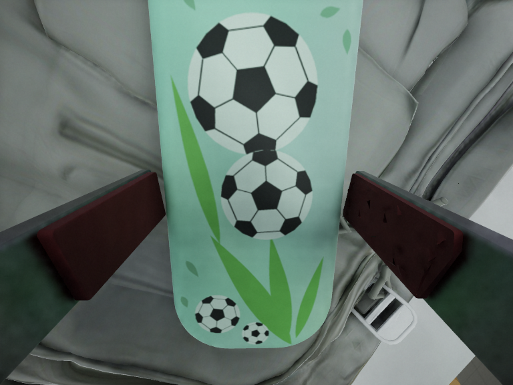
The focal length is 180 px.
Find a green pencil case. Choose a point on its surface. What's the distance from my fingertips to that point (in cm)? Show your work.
Where the fingertips would meet: pixel (254, 194), depth: about 7.9 cm
Green pencil case: pixel (213, 68), depth: about 6.3 cm
Forward = object depth - fingertip depth = 6.3 - 7.9 = -1.6 cm
Right of the fingertips: about -1.5 cm
Down from the fingertips: about -4.6 cm
Total distance = sqrt(forward^2 + right^2 + down^2) = sqrt((-1.6)^2 + (-1.5)^2 + (-4.6)^2) = 5.1 cm
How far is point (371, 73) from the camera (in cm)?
11.2
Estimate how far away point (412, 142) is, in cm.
12.7
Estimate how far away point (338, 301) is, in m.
0.128
